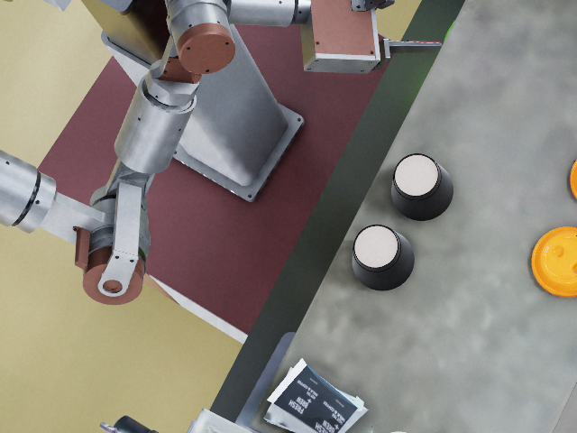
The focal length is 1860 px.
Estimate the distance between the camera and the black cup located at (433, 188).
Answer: ~2.34 meters.
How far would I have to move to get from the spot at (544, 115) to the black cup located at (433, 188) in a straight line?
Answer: ~0.19 meters.
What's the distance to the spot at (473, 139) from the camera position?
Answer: ~2.42 meters.
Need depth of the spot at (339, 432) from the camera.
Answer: ~2.32 meters.
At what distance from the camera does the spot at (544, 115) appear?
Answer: ~2.42 meters.
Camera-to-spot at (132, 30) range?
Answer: ~2.58 meters.
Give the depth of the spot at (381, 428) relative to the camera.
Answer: ~2.34 meters.
